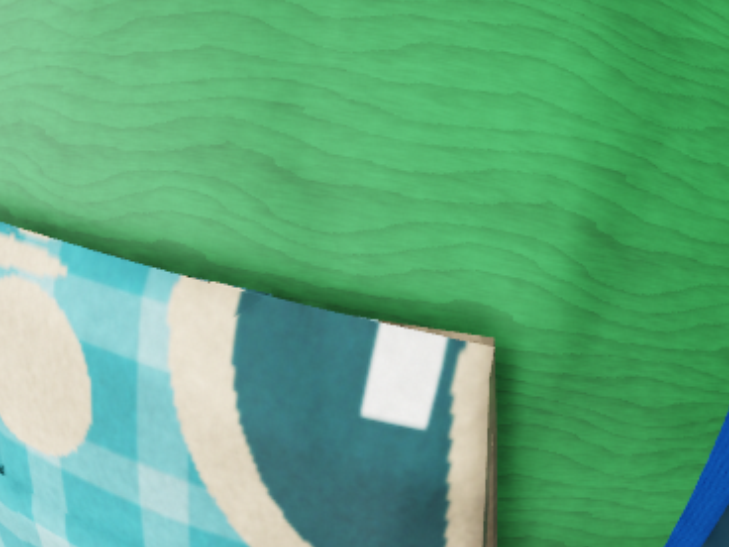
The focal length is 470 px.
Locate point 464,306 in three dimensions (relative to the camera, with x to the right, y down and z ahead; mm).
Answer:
(19, 6, 90)

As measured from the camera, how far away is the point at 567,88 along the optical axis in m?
0.079

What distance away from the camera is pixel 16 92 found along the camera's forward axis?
0.095m

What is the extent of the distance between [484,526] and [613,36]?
105 mm

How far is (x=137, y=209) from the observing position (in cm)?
9.6

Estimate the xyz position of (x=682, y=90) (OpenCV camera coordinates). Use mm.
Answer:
(63, -38, 75)

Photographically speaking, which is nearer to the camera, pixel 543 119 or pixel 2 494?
pixel 543 119

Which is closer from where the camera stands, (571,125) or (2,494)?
(571,125)

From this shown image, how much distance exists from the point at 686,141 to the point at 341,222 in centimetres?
7.2

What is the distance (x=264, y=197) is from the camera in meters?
0.091

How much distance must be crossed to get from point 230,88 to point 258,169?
0.018 meters

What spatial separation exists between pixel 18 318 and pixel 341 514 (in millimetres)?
91

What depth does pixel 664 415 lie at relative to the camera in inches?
3.52

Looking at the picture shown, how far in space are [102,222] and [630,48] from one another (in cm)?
12.0

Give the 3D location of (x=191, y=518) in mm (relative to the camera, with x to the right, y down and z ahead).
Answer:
(-43, 57, 97)

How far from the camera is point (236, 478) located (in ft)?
0.307

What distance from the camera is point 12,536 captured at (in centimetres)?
11.0

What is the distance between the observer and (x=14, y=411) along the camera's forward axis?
10.1 centimetres

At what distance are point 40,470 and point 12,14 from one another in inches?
4.84

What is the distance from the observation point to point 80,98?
3.65 inches
